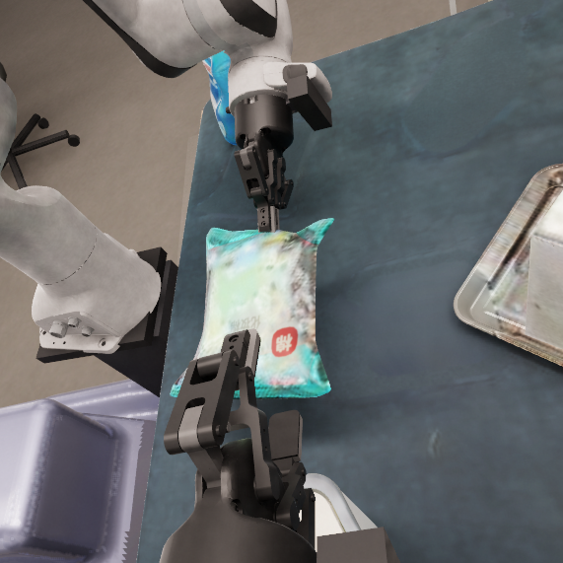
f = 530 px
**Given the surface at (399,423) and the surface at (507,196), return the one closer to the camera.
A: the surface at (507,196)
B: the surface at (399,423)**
B: the surface at (399,423)

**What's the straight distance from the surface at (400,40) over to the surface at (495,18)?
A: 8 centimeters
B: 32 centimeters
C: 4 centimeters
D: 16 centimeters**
D: 16 centimeters

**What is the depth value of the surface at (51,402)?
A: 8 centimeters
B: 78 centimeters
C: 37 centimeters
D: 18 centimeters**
B: 78 centimeters

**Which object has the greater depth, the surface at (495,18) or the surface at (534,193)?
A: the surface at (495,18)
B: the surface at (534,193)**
A: the surface at (495,18)

